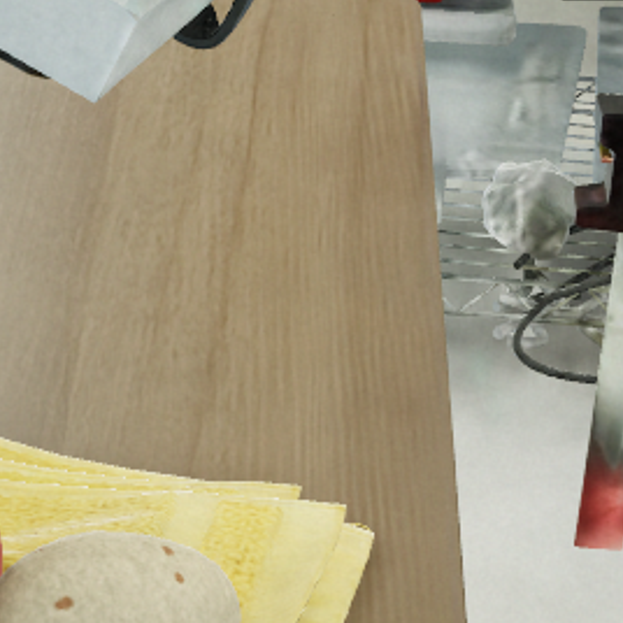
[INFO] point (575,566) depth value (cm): 209.9
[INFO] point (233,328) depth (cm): 86.4
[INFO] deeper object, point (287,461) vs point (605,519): point (605,519)
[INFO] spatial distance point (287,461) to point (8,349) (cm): 9.5
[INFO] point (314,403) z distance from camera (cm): 82.9
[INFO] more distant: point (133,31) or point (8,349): point (8,349)
